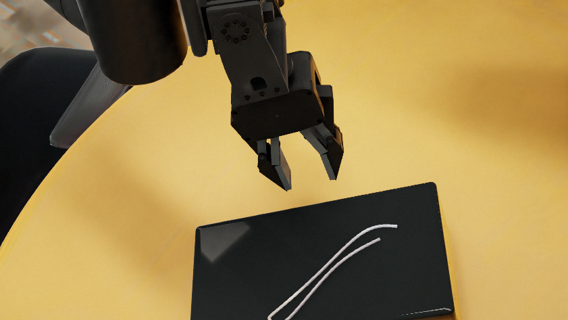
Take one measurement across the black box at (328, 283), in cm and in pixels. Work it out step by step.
Physical size ≈ 24.7 cm
Edge pixels: (191, 305), (453, 265)
Apparent size = √((453 - 191)² + (305 - 265)²) = 265 px
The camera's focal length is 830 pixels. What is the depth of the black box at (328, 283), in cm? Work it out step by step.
Distance from the camera = focal length × physical size / apparent size = 830 × 24.7 / 265 = 77.4 cm
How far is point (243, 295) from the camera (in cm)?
78.7
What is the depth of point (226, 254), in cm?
82.0
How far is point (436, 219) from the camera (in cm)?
75.7
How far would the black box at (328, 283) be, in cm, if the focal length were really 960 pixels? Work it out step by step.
Distance from the camera = focal length × physical size / apparent size = 960 × 24.7 / 265 = 89.5 cm
